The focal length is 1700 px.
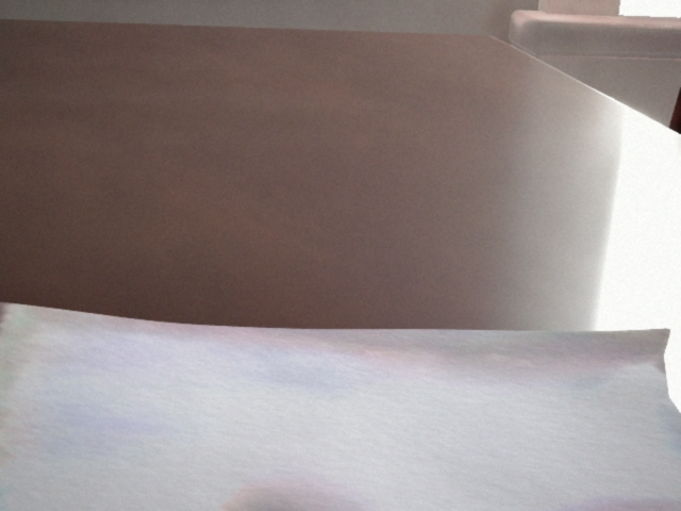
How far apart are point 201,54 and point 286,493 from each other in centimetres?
44.0

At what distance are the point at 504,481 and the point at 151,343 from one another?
9.4 centimetres

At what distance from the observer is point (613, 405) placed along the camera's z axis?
14.28 inches

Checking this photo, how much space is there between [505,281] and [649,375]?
7.5 cm

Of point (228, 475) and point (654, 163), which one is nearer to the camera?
point (228, 475)

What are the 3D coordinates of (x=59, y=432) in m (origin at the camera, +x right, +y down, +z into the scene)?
(-0.053, 0.034, 0.322)

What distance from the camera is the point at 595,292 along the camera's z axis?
0.447 meters

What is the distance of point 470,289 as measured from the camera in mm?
440

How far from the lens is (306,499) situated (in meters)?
0.305

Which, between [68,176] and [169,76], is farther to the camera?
[169,76]

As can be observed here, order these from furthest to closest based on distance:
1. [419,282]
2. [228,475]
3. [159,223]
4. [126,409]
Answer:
[159,223]
[419,282]
[126,409]
[228,475]

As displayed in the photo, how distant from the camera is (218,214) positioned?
1.601 ft

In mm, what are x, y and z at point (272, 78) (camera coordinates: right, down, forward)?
(-27, -72, 689)

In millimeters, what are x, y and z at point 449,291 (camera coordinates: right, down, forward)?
(28, 9, 437)

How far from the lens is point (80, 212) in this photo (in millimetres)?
478

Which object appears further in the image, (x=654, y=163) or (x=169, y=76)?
(x=169, y=76)

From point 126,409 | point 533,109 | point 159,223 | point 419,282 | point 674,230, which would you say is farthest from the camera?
point 533,109

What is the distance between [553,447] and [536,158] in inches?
10.39

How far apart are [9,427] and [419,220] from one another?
20.3 centimetres

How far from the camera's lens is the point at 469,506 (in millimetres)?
309

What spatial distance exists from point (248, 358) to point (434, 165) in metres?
0.208

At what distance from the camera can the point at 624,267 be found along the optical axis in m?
0.471

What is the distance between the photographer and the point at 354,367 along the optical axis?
37.3 centimetres
